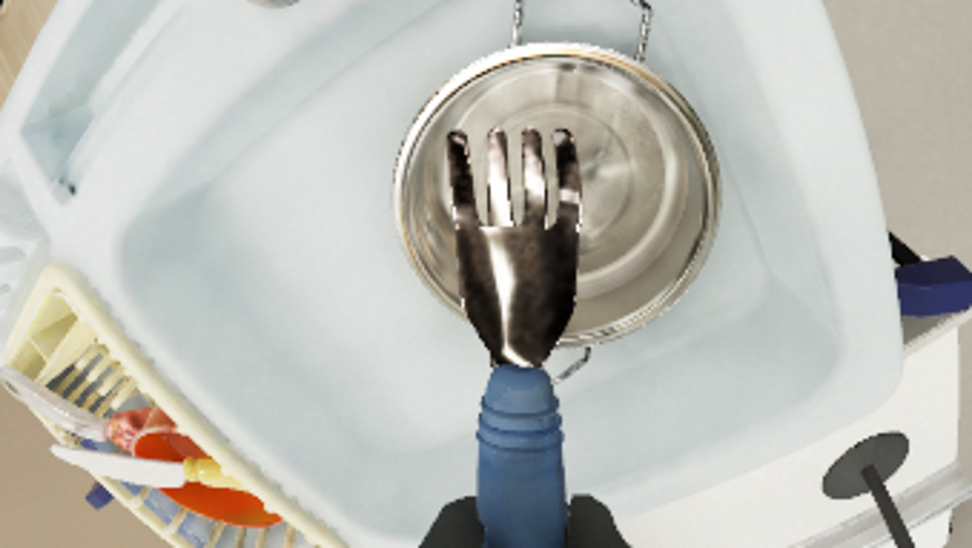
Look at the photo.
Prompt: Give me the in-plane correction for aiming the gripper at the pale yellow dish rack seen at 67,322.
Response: Left 217 mm, up 33 mm.

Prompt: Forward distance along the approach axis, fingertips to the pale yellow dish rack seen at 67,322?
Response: 44 mm.

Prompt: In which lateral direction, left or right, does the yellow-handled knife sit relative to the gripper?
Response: Left.

